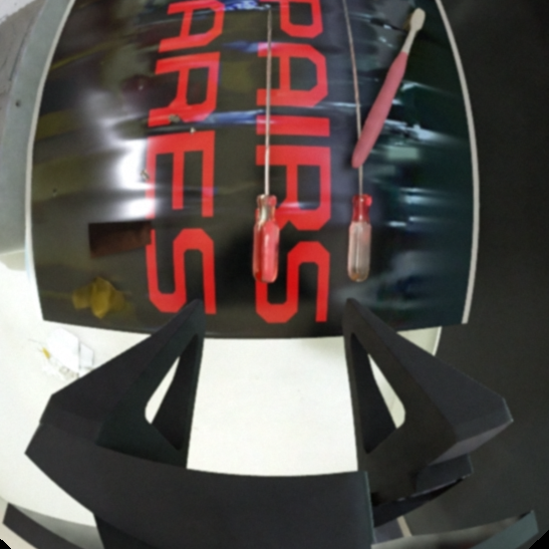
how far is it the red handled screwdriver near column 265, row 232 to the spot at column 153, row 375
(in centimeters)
Somewhere around 11.5 cm.
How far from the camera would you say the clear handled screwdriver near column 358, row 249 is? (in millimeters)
That's 168 mm.
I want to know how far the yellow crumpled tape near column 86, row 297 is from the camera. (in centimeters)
Depth: 17.9 cm.
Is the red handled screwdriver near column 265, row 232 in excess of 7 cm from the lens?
Yes.
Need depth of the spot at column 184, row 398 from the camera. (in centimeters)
I'd say 9.2 cm.
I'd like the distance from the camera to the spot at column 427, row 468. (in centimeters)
4.8 cm, roughly.
